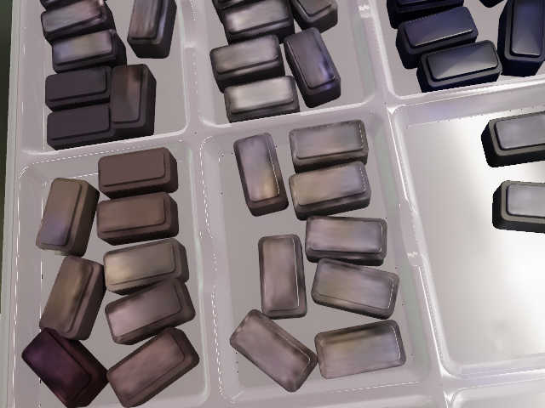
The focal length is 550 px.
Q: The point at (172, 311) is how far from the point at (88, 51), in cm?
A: 10.9 centimetres
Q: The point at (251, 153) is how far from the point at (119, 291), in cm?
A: 6.7 centimetres
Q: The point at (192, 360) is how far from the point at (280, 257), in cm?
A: 4.4 centimetres
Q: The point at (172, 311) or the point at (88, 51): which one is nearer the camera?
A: the point at (172, 311)
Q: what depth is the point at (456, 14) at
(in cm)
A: 20.3 centimetres
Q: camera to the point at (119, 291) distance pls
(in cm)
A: 19.1 centimetres
